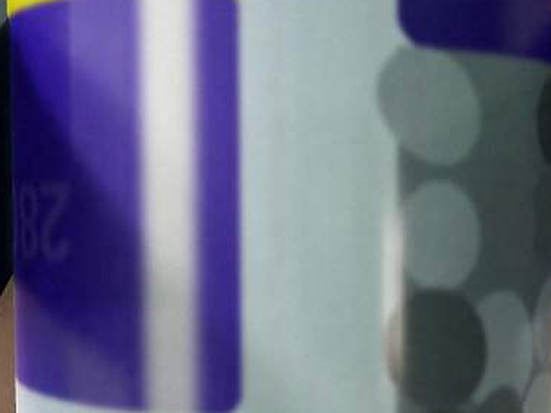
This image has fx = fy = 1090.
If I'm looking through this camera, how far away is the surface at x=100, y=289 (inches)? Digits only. 3.1
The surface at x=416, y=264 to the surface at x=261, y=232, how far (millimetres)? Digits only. 11
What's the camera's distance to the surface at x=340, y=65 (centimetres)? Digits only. 7.4
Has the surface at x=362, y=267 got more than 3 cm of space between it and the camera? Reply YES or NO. YES
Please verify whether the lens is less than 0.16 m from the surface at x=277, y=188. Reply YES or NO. YES
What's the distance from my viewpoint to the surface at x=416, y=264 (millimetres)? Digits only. 75
